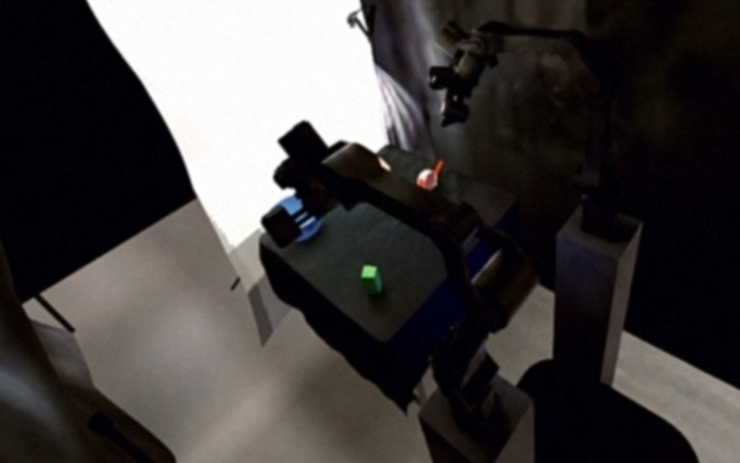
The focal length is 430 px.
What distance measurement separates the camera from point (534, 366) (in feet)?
4.403

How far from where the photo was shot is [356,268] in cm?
106.2

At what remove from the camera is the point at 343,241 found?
44.76 inches

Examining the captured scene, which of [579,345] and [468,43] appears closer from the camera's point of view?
[468,43]

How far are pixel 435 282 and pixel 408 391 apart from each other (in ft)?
0.759

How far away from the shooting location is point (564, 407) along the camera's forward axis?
1.240 m

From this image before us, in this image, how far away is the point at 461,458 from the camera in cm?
75.7

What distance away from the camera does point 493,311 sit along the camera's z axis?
460 millimetres

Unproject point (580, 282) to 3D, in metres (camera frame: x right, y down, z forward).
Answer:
(0.507, 0.121, 1.035)

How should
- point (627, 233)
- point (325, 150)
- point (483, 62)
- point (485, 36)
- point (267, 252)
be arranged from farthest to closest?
1. point (267, 252)
2. point (627, 233)
3. point (483, 62)
4. point (485, 36)
5. point (325, 150)

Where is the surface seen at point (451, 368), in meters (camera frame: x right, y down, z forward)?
(0.120, 0.195, 0.667)

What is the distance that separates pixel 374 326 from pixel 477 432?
279 millimetres

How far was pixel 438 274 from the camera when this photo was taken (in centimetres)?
99.0

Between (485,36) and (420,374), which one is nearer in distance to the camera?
(485,36)

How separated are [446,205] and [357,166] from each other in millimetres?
136

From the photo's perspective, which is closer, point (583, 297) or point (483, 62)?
point (483, 62)

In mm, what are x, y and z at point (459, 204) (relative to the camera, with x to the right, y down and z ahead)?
(100, -31, 478)

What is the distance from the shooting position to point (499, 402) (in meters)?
0.775

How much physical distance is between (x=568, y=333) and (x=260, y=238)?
0.878 m

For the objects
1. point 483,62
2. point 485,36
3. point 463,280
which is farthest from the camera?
point 483,62

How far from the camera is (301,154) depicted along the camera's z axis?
2.047 feet

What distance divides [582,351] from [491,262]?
35.18 inches

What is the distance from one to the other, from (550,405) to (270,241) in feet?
2.917
